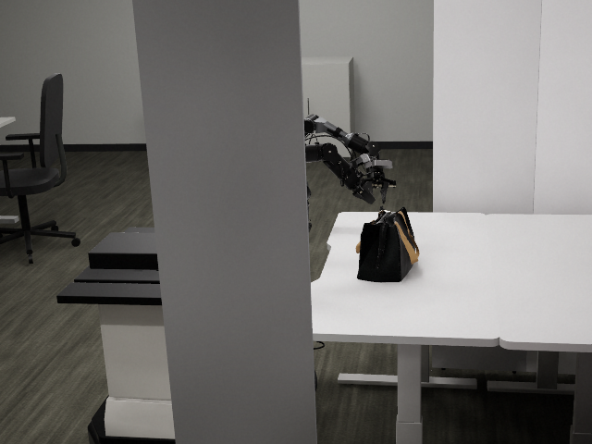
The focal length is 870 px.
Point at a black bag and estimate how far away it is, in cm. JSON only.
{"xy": [385, 259], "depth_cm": 289.0}
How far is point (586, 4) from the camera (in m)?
3.284
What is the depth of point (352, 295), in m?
2.802
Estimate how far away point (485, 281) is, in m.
2.865
